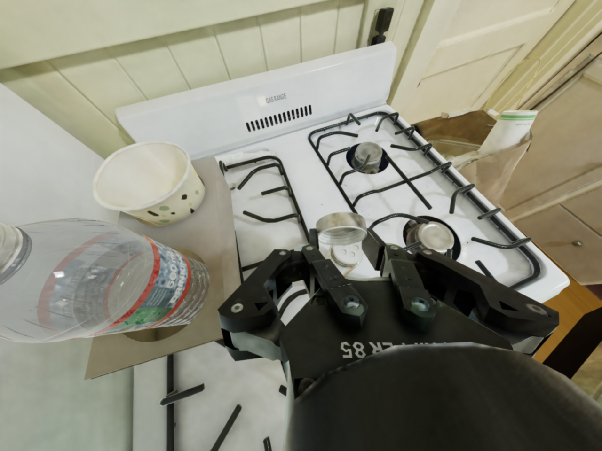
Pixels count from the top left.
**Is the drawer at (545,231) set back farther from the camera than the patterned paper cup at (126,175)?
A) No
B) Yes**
B)

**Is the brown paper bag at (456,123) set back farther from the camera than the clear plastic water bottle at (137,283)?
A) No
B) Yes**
B)

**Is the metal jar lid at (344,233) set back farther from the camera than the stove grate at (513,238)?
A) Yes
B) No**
B)

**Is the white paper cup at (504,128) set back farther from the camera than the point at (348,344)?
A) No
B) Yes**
B)

